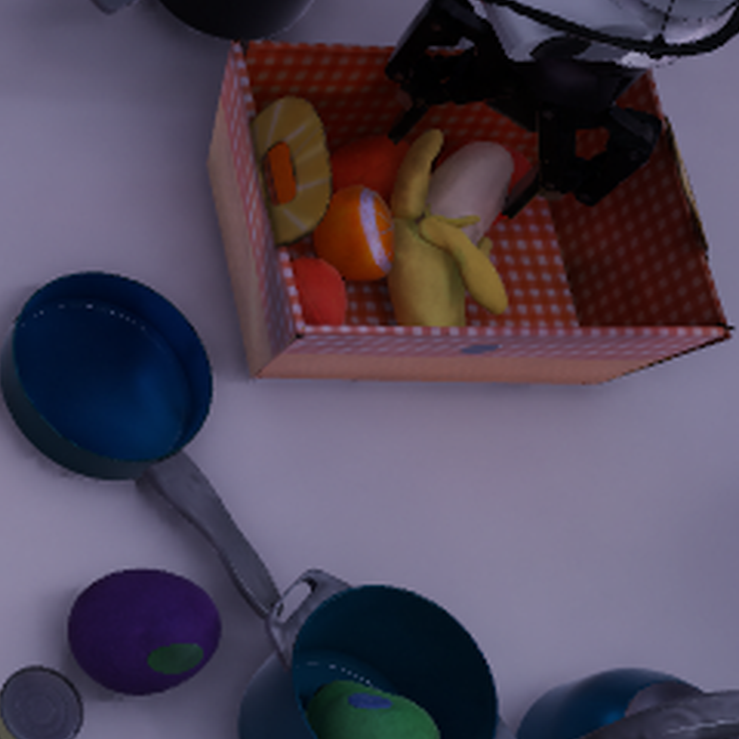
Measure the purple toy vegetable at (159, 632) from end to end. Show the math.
True size: about 7.7 cm
Edges: (67, 632), (220, 632)
Size in pixels = 220 - 67 = 153 px
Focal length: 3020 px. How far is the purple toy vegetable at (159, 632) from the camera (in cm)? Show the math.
Depth = focal length * true size / size in pixels = 3020 * 7.7 / 153 = 152.0 cm
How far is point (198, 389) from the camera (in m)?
1.612
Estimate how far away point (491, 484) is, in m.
1.670
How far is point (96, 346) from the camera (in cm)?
161.8
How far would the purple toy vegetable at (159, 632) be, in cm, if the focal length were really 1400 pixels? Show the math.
Depth = focal length * true size / size in pixels = 1400 * 7.7 / 153 = 70.5 cm
